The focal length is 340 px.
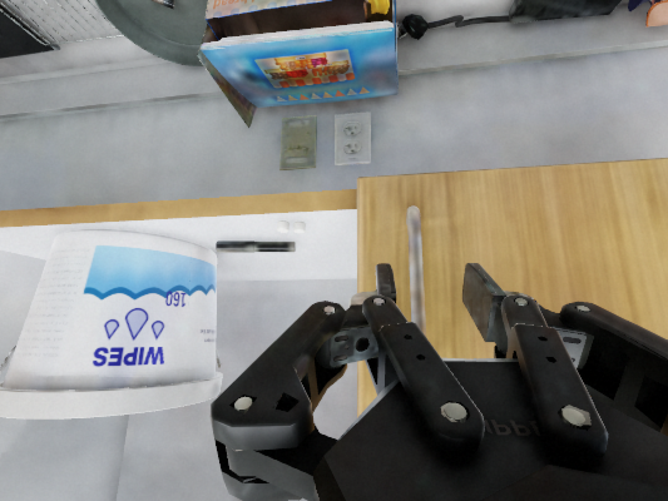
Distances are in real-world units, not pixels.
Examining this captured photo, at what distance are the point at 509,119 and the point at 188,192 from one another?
635 mm

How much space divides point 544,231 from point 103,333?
351 mm

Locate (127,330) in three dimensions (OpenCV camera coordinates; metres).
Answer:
(-0.179, 0.069, 0.300)

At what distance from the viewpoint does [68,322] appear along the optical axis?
29.3 centimetres

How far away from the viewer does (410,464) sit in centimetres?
6.7

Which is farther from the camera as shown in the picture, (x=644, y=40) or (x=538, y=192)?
(x=644, y=40)

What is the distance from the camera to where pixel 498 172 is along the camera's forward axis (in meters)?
0.228

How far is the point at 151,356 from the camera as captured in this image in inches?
11.99

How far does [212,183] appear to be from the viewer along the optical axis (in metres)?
0.691

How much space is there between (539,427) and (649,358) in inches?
1.93

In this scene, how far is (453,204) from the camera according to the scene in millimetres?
228

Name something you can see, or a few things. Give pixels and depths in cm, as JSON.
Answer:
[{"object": "white wipes bucket", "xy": [89, 312], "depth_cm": 29.6}, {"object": "black marker", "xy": [234, 244], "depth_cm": 34.8}]

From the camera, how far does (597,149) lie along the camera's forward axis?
55.9 centimetres

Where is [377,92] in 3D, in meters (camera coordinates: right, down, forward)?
(0.082, -0.291, 0.614)

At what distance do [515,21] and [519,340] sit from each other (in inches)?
29.80

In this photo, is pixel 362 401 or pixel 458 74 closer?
pixel 362 401

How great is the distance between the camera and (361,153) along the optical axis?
638 millimetres
